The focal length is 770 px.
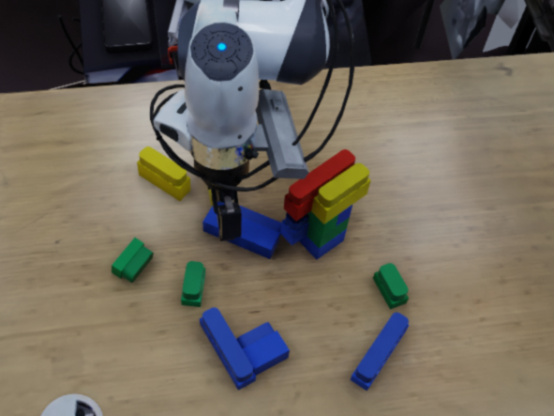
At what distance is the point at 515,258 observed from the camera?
1333 mm

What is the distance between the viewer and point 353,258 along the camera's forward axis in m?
1.312

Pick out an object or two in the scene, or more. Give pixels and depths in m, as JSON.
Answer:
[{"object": "short blue block", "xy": [261, 343], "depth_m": 1.181}, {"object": "green block", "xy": [192, 274], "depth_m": 1.230}, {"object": "blue long block", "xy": [365, 367], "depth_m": 1.161}, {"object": "black rectangular slab", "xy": [118, 27], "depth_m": 1.619}, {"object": "red block", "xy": [305, 197], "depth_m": 1.174}]

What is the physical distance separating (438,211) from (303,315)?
325mm

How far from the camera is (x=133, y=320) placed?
1222mm

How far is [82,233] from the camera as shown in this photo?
4.282 feet

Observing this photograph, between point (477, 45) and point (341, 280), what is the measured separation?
1678 millimetres

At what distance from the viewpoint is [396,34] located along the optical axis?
270.3 cm

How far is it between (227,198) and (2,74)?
1.719 m

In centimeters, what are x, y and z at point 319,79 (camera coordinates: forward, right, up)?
(153.5, 8.4, 25.6)

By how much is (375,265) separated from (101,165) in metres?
0.520

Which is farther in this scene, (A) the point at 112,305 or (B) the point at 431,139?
(B) the point at 431,139

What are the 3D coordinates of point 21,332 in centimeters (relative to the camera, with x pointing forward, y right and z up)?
(119.9, -40.1, -19.5)

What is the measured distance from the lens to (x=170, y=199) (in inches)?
53.32

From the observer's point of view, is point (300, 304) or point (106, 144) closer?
point (300, 304)

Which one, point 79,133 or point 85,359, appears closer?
point 85,359

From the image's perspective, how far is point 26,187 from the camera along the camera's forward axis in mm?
1349

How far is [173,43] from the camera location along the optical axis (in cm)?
159.6
